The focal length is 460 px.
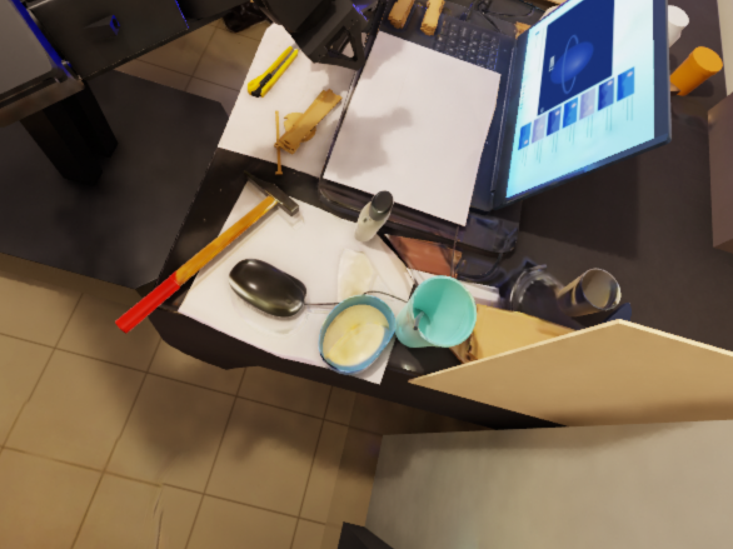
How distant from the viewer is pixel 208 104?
1325mm

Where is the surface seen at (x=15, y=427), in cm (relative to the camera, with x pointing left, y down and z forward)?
(91.2, 39.6, 117.4)

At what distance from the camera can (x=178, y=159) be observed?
1246 millimetres

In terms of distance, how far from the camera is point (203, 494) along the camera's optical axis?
1.201 m

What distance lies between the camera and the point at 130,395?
1.250 meters

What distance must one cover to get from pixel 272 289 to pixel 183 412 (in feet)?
2.846

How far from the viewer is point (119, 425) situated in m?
1.220

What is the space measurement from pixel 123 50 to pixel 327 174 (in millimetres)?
309

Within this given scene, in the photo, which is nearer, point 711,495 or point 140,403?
point 711,495

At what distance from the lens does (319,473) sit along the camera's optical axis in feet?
4.174

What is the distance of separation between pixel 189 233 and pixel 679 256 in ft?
2.483

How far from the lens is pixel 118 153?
1.219m

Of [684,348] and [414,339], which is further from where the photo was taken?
[414,339]

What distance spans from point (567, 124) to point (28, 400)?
4.621 ft

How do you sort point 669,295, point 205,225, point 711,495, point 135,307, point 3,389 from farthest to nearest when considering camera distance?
point 3,389, point 669,295, point 205,225, point 135,307, point 711,495

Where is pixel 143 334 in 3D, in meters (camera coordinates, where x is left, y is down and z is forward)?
(0.645, 0.173, 1.312)

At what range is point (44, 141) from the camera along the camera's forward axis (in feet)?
3.337
